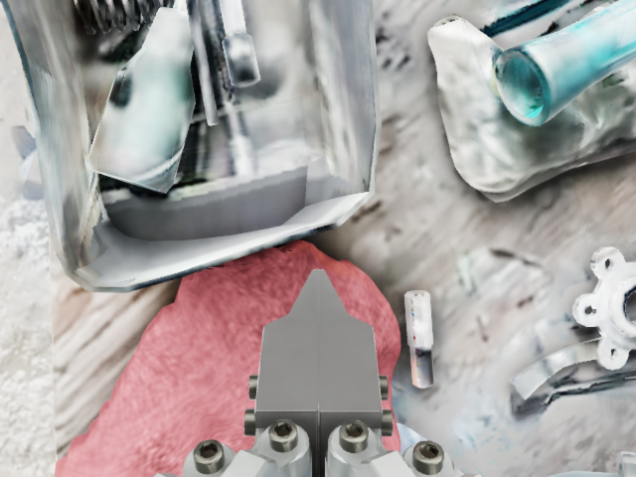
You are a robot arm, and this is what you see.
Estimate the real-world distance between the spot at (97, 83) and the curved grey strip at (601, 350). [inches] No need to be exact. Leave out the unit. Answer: 11
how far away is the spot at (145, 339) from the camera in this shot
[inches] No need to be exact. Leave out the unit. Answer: 11
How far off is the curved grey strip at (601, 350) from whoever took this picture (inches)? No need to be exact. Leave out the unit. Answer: 13
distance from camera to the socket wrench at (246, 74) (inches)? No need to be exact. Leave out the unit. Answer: 11
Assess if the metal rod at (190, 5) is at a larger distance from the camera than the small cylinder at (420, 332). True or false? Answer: False
